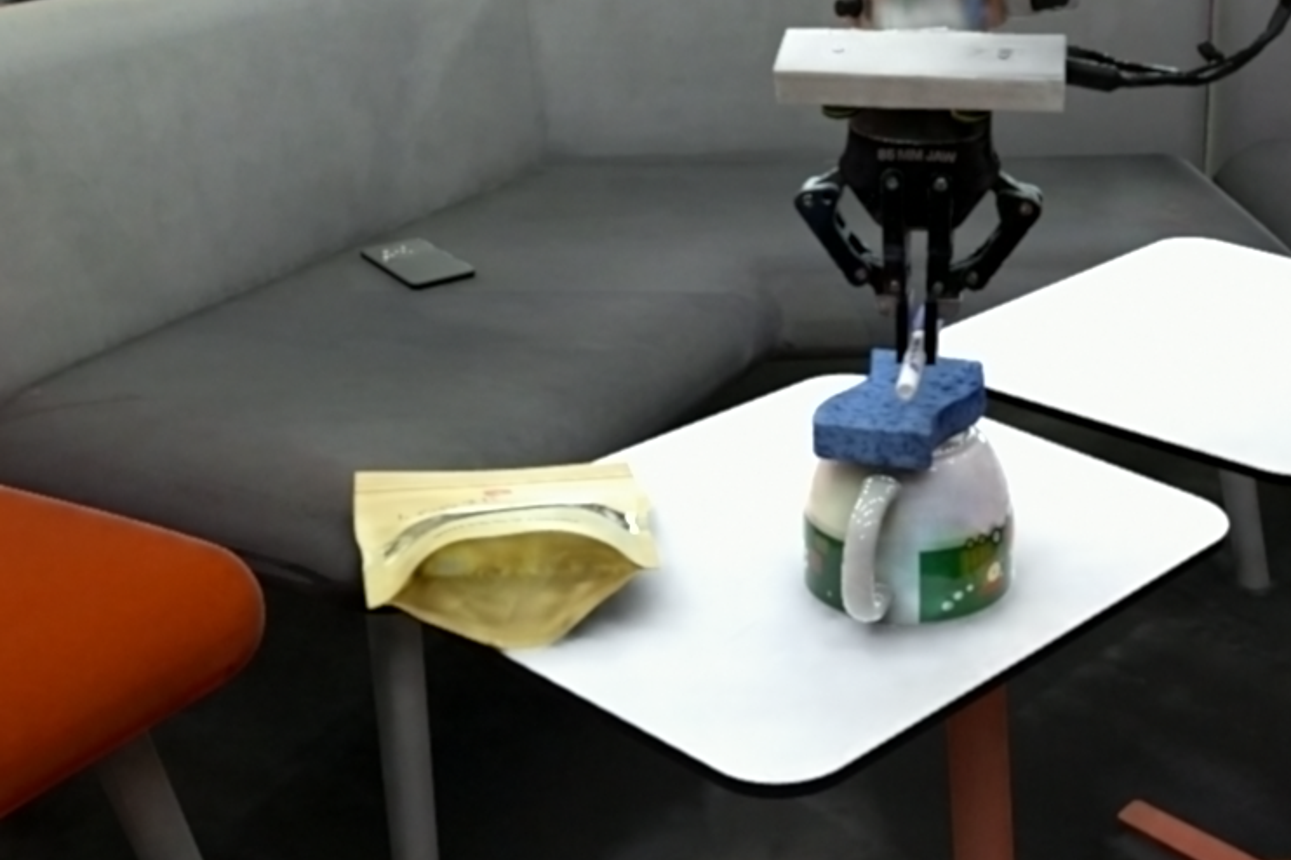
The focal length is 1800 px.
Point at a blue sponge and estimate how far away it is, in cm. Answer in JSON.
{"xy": [869, 423], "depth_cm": 94.5}
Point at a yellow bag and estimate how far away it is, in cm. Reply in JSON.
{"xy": [531, 571], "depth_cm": 96.9}
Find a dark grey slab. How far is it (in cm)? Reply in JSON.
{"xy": [416, 262], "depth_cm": 209.4}
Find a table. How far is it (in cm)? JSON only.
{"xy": [1138, 368], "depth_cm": 133.1}
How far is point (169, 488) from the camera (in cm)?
161.4
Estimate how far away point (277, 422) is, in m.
1.673
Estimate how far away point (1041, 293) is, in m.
1.491
